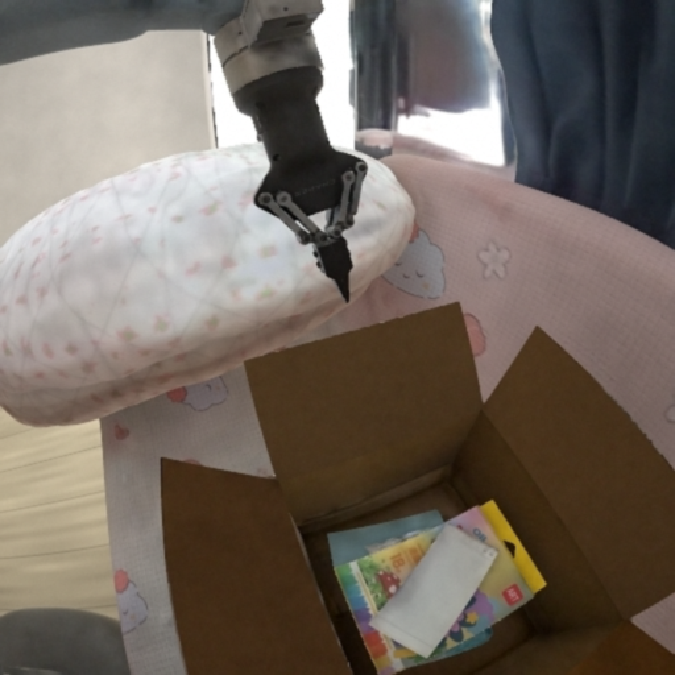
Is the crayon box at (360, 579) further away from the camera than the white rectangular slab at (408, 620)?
Yes
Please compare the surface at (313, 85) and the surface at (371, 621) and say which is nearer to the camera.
The surface at (313, 85)
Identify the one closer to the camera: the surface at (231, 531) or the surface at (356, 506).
The surface at (231, 531)
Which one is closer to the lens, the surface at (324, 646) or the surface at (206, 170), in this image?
The surface at (324, 646)
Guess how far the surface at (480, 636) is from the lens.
Roughly 227 millimetres
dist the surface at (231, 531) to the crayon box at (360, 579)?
Roughly 149 millimetres
